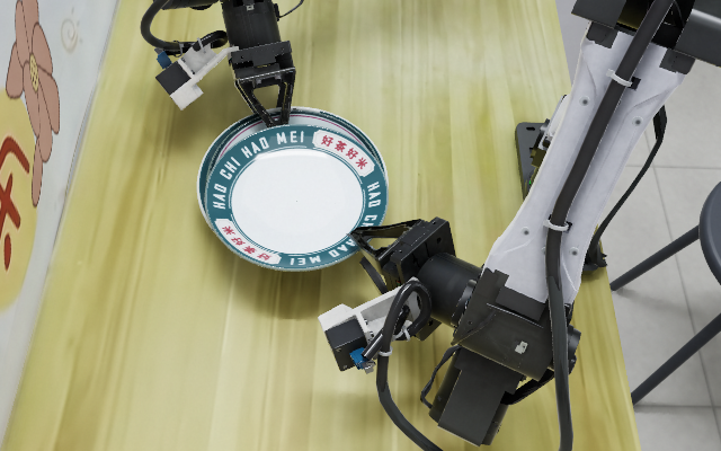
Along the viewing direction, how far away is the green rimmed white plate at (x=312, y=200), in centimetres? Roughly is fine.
~78 cm
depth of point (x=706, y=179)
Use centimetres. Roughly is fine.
~181 cm
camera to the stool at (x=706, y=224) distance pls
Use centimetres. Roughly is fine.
~119 cm
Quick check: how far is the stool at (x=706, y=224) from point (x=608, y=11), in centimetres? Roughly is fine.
~88 cm
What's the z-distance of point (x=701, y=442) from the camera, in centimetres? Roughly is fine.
~148 cm
